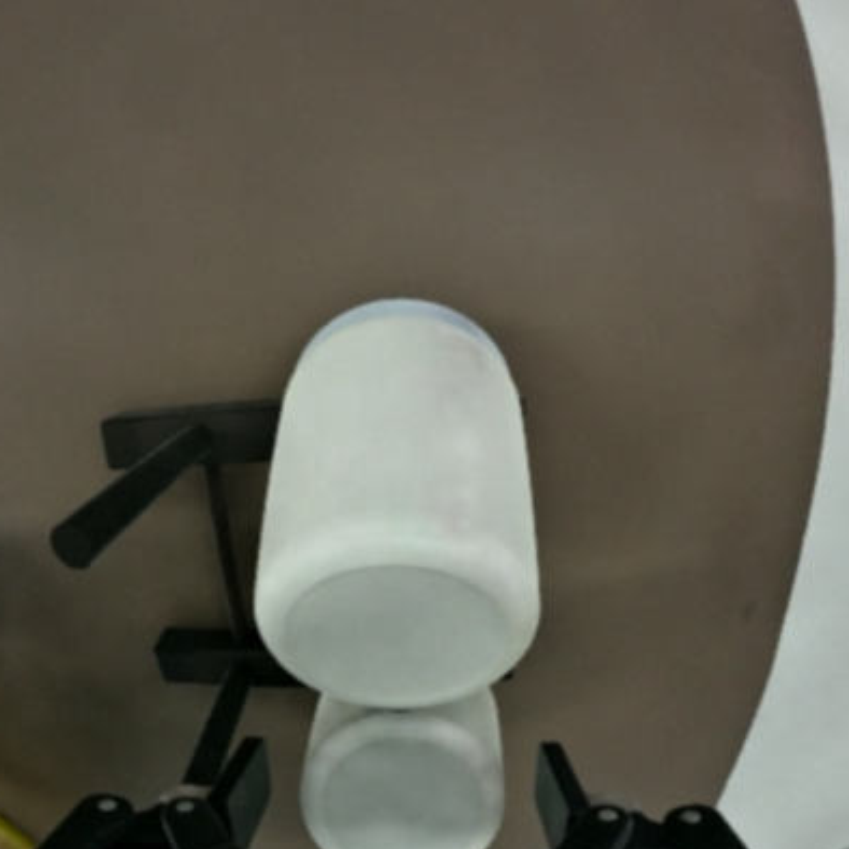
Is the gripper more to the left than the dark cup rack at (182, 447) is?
No.

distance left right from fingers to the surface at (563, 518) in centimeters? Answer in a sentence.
The arm's lateral step to align the jaws with the surface at (563, 518) is 7.0 cm to the right.

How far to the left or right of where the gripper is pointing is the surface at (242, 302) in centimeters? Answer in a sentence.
The horizontal offset in the image from the tool tip to the surface at (242, 302) is 6.6 cm to the left.

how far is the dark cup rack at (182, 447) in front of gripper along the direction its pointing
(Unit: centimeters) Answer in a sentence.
Looking down the gripper's axis, the fingertips are behind the dark cup rack at (182, 447) by 2.1 cm.

